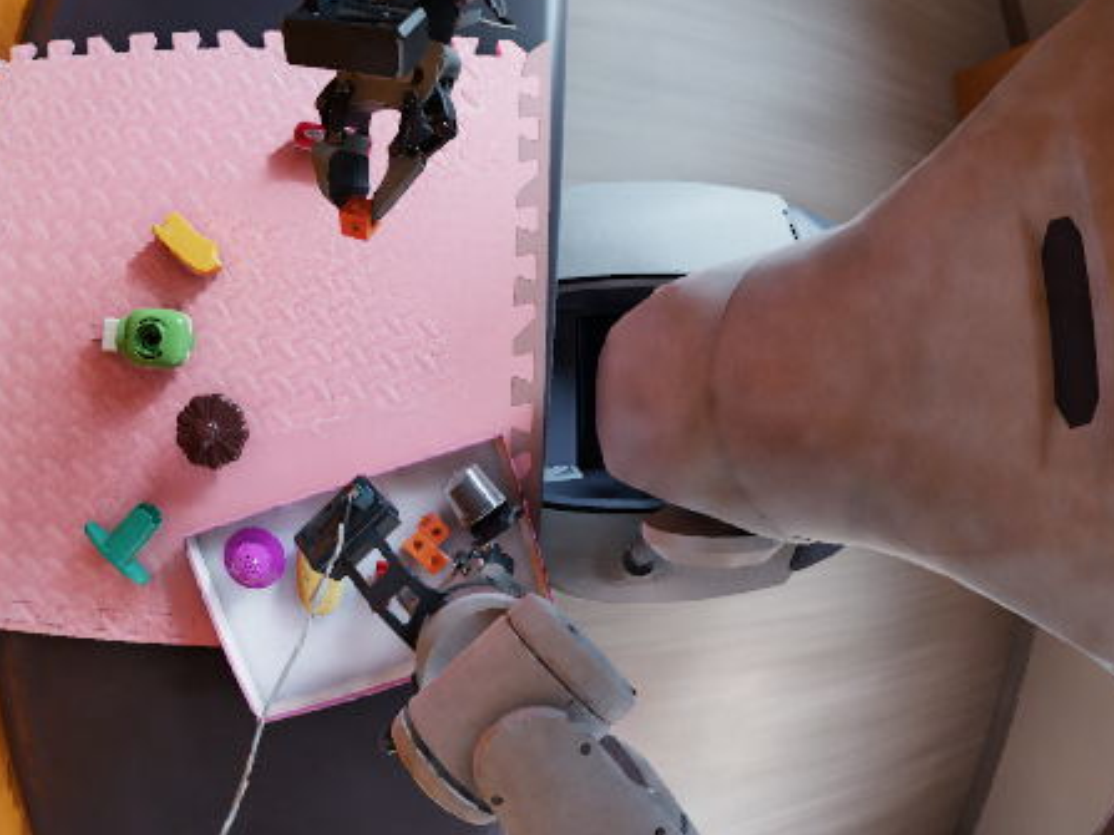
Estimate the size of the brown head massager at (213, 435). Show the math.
Physical size ≈ 6.6 cm
Edge pixels: (213, 393), (213, 471)
Apparent size = 471 - 393 = 78 px
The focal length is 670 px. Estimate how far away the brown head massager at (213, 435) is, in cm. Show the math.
Depth = focal length * physical size / apparent size = 670 * 6.6 / 78 = 56.7 cm
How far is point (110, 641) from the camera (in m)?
0.56
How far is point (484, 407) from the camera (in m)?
0.61
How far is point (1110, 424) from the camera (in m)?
0.14
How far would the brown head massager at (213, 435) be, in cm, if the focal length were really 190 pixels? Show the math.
Depth = focal length * physical size / apparent size = 190 * 6.6 / 78 = 16.1 cm
